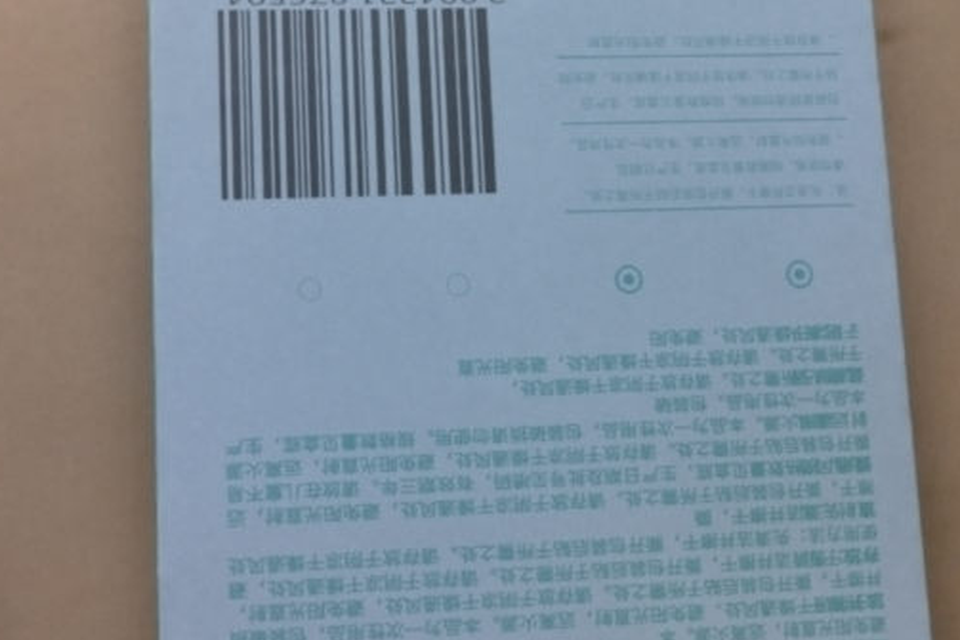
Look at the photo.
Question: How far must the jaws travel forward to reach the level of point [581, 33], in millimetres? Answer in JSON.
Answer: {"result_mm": 39}

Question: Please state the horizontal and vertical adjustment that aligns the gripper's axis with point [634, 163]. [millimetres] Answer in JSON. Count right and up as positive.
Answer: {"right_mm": 11, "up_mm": 27}

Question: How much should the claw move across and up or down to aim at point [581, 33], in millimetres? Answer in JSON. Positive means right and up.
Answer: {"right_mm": 6, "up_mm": 39}

